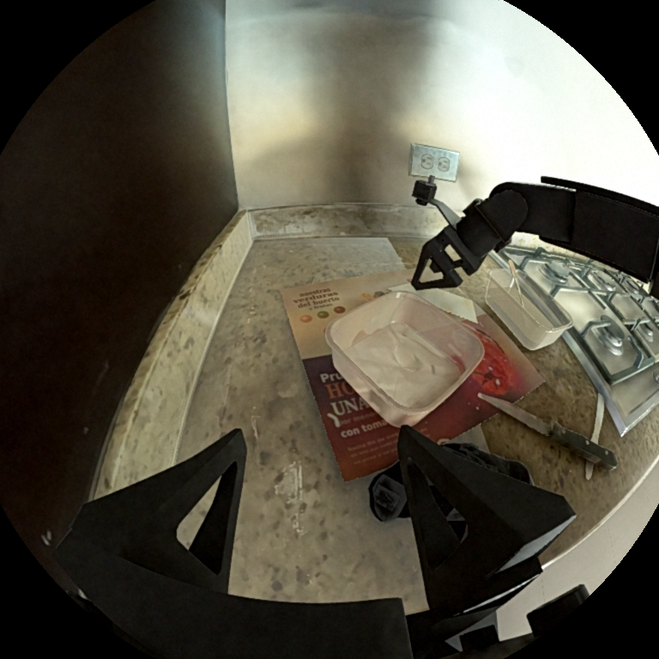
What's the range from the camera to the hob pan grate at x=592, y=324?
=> The hob pan grate at x=592, y=324 sits about 26.5 centimetres away.
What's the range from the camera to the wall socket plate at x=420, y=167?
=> The wall socket plate at x=420, y=167 sits about 44.7 centimetres away.
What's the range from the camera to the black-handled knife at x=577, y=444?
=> The black-handled knife at x=577, y=444 sits about 16.9 centimetres away.
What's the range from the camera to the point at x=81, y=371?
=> The point at x=81, y=371 sits about 11.8 centimetres away.
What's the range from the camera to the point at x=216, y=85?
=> The point at x=216, y=85 sits about 26.9 centimetres away.
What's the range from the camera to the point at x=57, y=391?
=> The point at x=57, y=391 sits about 9.2 centimetres away.
